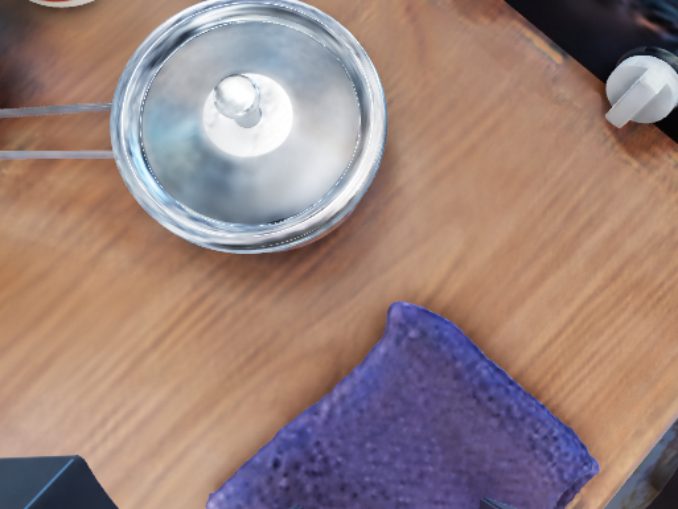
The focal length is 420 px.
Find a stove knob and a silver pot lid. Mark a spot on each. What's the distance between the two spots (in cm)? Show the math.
Stove knob: at (642, 89), depth ≈ 16.1 cm
Silver pot lid: at (266, 93), depth ≈ 15.4 cm
Gap across the image ≈ 14.1 cm
Depth gap = 16.1 − 15.4 = 0.7 cm
Straight-line distance = √(gap across the image² + depth gap²) = √(14.1² + 0.7²) = 14.1 cm
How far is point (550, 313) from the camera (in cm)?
17.8
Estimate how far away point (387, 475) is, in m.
0.156
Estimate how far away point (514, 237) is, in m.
0.181
